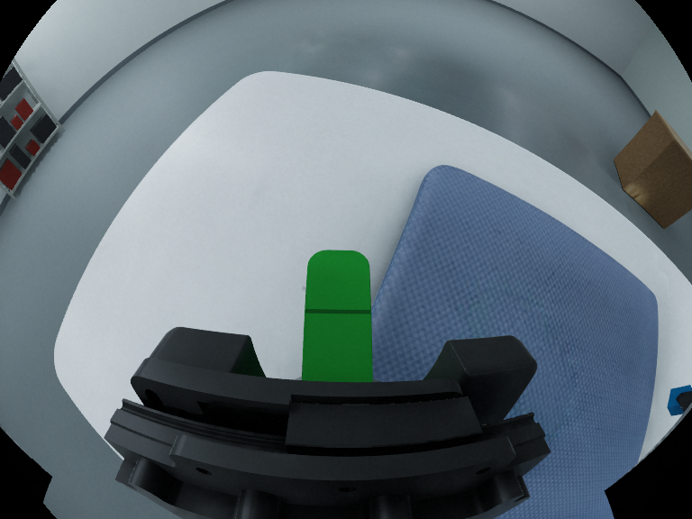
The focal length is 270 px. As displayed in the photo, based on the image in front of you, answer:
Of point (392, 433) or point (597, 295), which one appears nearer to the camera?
point (392, 433)

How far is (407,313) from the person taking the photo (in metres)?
0.209

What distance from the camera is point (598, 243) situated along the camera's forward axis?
26.8cm

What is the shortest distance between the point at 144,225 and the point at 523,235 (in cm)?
43.7

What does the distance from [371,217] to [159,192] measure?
10.69 inches

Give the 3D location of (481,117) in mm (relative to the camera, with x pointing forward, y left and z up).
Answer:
(1484, -922, 965)

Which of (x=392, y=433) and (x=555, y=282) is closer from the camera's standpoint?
(x=392, y=433)

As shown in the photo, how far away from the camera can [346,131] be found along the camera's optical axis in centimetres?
32.0

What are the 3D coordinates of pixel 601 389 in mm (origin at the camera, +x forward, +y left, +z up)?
(172, -280, -143)

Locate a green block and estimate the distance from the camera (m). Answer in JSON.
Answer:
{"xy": [347, 351], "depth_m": 0.109}

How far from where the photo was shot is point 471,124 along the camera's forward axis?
34.0cm

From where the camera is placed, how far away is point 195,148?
31.1 centimetres

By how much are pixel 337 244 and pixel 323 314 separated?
146 millimetres

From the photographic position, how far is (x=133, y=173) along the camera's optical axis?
1.263 metres

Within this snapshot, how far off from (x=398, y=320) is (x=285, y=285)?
4.17 inches

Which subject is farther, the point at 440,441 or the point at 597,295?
the point at 597,295

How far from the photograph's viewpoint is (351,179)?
0.944 feet

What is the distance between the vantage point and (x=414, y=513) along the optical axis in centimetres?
2.9
